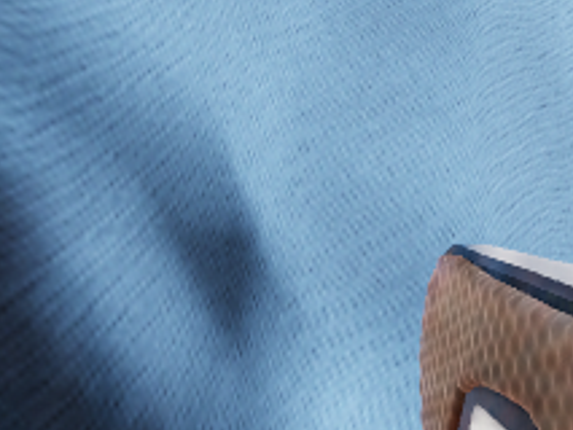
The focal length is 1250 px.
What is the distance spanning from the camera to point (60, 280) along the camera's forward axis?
4.20 inches

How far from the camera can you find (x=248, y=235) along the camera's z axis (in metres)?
0.117

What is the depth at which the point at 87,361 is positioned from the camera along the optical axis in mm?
105

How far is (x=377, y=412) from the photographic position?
0.115 m

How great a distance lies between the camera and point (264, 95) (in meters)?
0.124

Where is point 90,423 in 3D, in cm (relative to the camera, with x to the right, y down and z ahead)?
(-1.6, 1.7, 10.3)

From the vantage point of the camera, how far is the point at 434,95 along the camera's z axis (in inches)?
5.11

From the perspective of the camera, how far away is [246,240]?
0.117 metres

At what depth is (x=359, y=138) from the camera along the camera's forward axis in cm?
12.6

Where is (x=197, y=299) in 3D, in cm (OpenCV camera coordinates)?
(-0.8, 0.8, 11.1)

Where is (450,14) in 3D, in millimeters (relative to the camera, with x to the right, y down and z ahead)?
(18, -22, 136)

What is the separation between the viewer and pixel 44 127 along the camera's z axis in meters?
0.110
